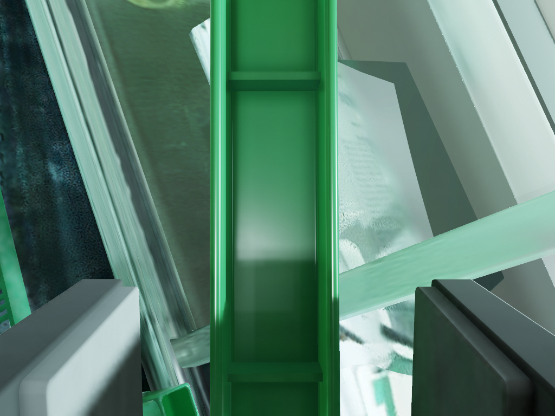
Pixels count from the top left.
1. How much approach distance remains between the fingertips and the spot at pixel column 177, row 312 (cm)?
roughly 25.0 cm
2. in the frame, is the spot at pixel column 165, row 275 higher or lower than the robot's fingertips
higher
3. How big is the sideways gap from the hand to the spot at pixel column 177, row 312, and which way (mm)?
63 mm to the left
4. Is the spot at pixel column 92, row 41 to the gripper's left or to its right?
left
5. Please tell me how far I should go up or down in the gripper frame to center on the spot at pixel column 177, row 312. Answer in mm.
73 mm down
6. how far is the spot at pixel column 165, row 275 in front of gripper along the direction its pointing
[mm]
roughly 257 mm
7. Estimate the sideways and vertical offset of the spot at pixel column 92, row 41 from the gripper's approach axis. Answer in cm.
12.6 cm to the left and 10.0 cm up
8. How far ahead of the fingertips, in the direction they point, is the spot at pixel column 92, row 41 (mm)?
roughly 306 mm
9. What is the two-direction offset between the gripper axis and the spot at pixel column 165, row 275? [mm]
71 mm to the left and 52 mm down
